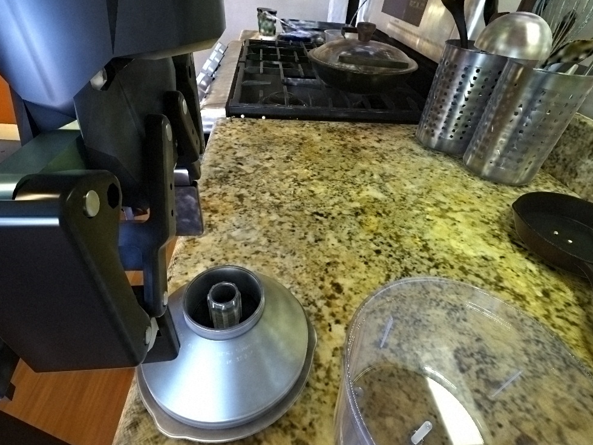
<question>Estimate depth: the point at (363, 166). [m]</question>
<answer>~0.546 m</answer>
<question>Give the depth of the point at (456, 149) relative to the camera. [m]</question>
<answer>~0.595 m</answer>
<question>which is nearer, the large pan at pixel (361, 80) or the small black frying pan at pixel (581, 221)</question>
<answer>the small black frying pan</answer>
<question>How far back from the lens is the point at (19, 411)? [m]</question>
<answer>~1.017 m</answer>
